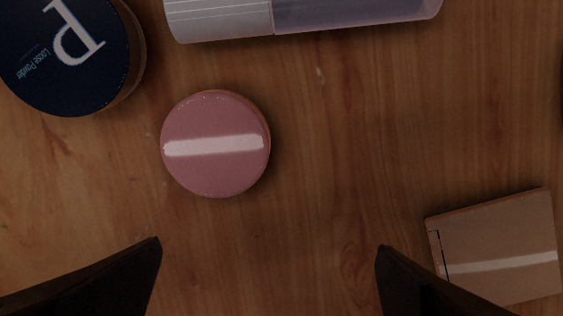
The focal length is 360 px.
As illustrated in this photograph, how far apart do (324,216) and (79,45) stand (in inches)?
5.91

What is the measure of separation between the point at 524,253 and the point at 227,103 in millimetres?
182

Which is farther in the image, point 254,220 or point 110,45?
point 254,220

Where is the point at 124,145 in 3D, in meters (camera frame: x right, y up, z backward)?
(-0.087, 0.007, -0.200)

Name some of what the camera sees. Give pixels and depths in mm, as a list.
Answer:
- pink round compact [223,154]: 181 mm
- beige square case [507,266]: 202 mm

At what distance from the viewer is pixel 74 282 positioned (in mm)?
94

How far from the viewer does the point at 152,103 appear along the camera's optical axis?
193mm

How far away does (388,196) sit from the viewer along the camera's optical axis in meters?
0.205

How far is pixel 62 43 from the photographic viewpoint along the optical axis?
0.525 feet

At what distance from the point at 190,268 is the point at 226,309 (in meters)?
0.036

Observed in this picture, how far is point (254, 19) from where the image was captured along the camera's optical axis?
154 mm

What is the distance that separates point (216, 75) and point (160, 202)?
81 millimetres

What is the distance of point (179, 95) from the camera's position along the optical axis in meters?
0.191

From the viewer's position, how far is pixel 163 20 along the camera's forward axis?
181 mm

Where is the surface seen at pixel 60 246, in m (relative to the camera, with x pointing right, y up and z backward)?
(-0.134, -0.054, -0.219)

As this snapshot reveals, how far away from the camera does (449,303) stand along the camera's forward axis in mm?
89
